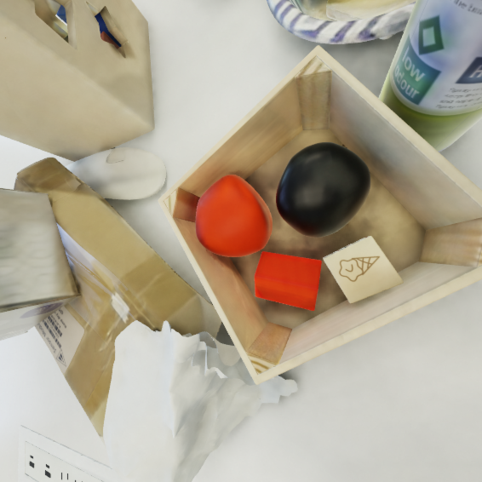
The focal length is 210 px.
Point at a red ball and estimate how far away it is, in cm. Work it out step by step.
Location: (244, 221)
Edge pixels: (204, 193), (260, 249)
Size in the image = √((260 - 204)² + (249 - 193)²) = 79 px
True size ≈ 5.6 cm
Distance from the camera = focal length · true size / size in the image = 210 · 5.6 / 79 = 14.9 cm
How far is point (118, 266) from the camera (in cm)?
17.4
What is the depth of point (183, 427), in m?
0.140
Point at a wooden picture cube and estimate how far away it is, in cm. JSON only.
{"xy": [365, 259], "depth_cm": 12.2}
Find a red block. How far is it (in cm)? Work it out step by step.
Location: (295, 284)
Edge pixels: (254, 275), (318, 285)
Size in the image = √((318 - 254)² + (285 - 275)²) = 65 px
True size ≈ 4.0 cm
Distance from the camera = focal length · true size / size in the image = 210 · 4.0 / 65 = 12.9 cm
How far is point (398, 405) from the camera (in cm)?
13.8
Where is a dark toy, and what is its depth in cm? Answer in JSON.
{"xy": [332, 180], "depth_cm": 11.6}
